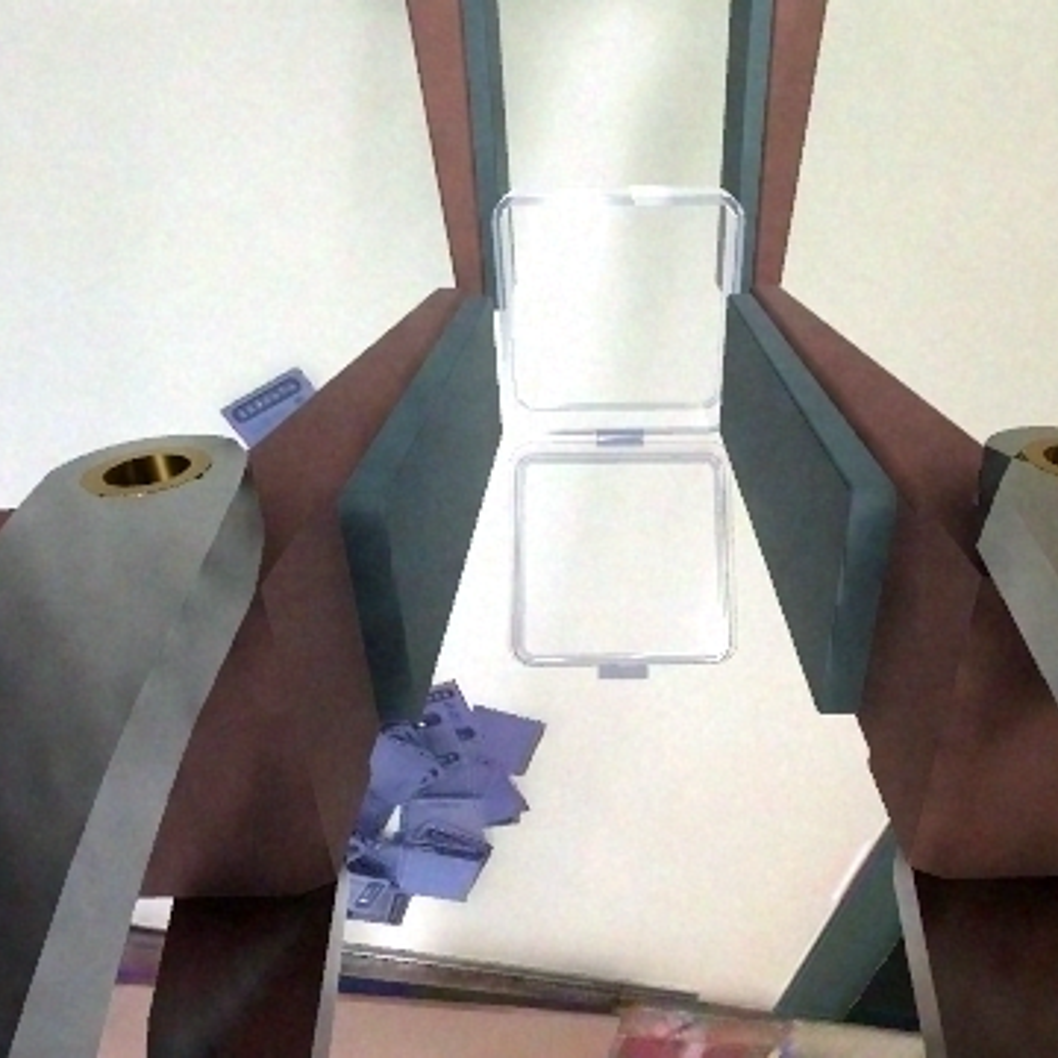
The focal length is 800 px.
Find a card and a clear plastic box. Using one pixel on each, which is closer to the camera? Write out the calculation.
Card: pixel (421, 874), depth ~ 36.8 cm
Clear plastic box: pixel (571, 321), depth ~ 13.4 cm
Compare the depths: 13.4 < 36.8
Closer: clear plastic box
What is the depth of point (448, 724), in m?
0.330
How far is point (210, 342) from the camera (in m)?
0.254
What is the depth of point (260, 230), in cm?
23.8
